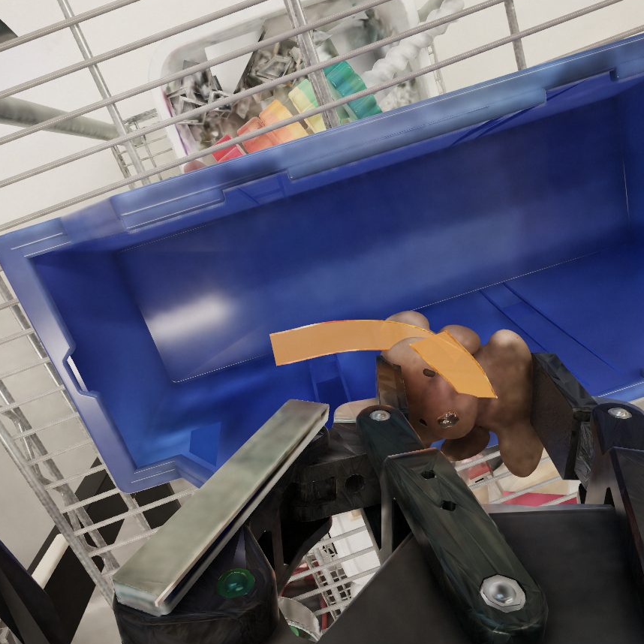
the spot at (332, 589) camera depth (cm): 40.1
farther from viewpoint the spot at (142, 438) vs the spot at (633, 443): spot at (142, 438)
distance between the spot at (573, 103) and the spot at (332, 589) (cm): 37.1
